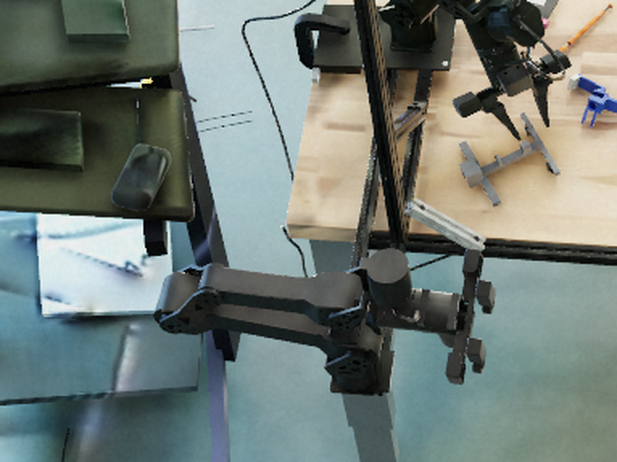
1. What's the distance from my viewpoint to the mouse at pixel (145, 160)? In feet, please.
13.5 feet.
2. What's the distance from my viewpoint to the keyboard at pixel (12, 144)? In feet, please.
13.7 feet.
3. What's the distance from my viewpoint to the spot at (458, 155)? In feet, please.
13.6 feet.
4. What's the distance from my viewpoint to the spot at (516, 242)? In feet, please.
13.3 feet.
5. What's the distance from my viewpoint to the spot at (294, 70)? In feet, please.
17.3 feet.
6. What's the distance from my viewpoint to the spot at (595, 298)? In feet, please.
16.1 feet.
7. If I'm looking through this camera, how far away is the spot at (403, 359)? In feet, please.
16.0 feet.
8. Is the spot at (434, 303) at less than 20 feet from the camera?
Yes.
